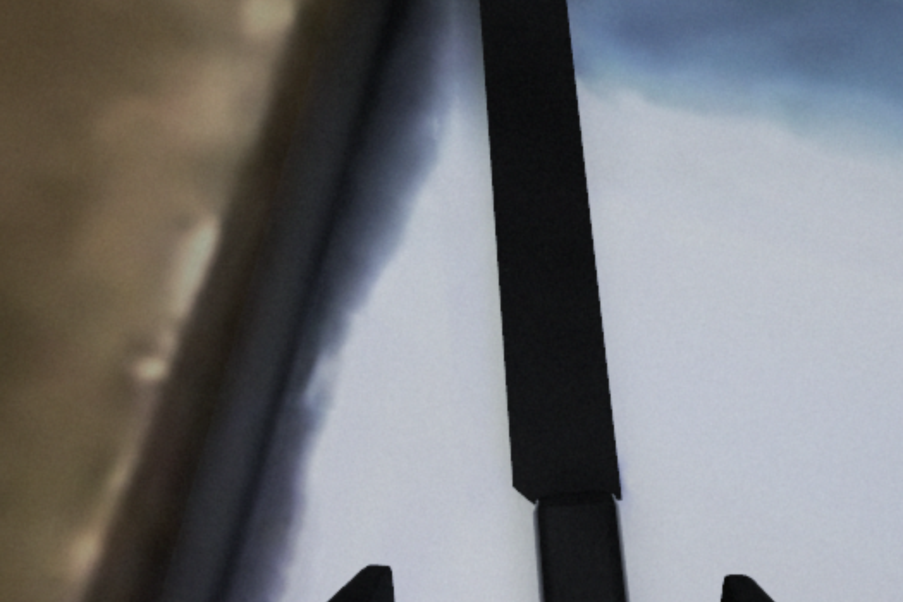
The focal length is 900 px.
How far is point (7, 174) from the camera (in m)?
0.189
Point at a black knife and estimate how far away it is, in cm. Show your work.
Location: (554, 178)
Edges: (503, 355), (605, 344)
Size in the image = sqrt((605 - 503)^2 + (355 - 344)^2) = 103 px
Actual size: about 2.4 cm
Distance from the camera = focal length * actual size / size in the image = 900 * 2.4 / 103 = 21.0 cm
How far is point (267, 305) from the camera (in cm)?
19.0
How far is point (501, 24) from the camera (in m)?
0.246
